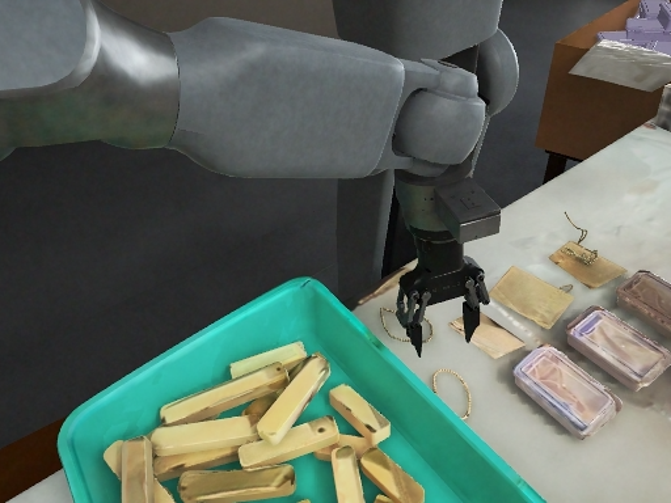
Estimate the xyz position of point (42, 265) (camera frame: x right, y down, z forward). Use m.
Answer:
(-1.088, 0.051, 1.910)

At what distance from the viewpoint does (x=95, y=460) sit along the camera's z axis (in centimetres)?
58.5

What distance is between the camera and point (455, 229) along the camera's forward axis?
0.445 meters

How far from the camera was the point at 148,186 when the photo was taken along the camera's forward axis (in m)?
2.251

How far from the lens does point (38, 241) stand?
2.016 metres

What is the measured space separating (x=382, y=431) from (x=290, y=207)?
5.095 feet

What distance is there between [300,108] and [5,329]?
68.60 inches

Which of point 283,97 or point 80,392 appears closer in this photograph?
point 283,97

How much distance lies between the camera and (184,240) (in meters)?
1.963

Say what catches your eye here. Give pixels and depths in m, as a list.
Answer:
- beige pouch [530,303]: 0.742 m
- beige block [269,432]: 0.568 m
- wooden block [228,393]: 0.617 m
- box [637,29]: 1.223 m

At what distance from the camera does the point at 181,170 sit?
232.8 centimetres

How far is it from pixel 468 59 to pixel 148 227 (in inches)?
65.27

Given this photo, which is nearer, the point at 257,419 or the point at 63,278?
the point at 257,419

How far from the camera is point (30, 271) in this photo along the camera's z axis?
1.888 m

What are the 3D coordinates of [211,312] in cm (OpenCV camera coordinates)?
(-40.5, 19.9, 168.0)

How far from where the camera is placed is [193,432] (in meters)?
0.598

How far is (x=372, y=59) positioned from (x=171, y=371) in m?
0.451

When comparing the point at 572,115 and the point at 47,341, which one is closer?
the point at 572,115
